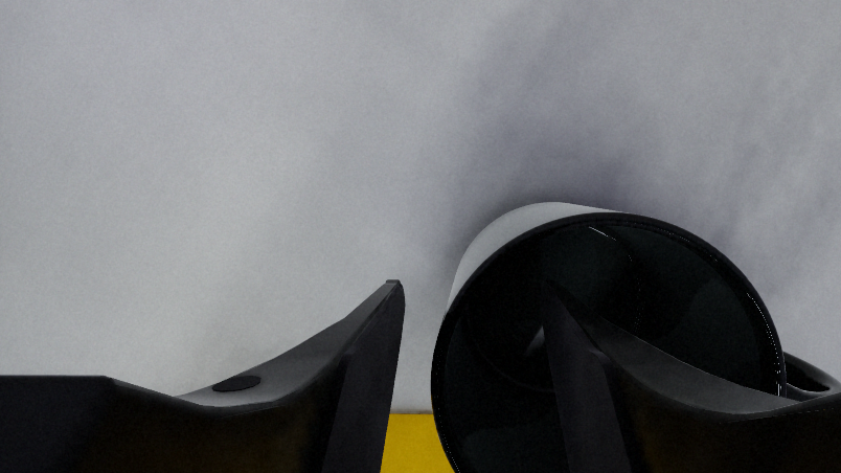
- Give me the side offset to the spot at pixel (37, 23), measured from the fingertips. No need to be exact.
- I'd say 19 cm left.
- Along the approach axis only, how far from the fingertips to the spot at pixel (37, 23)? No need to be exact.
- 11 cm along the approach axis.
- Along the line the hand is pointing, how far ahead of the fingertips does the spot at pixel (457, 211) lie? No need to be exact.
- About 6 cm.
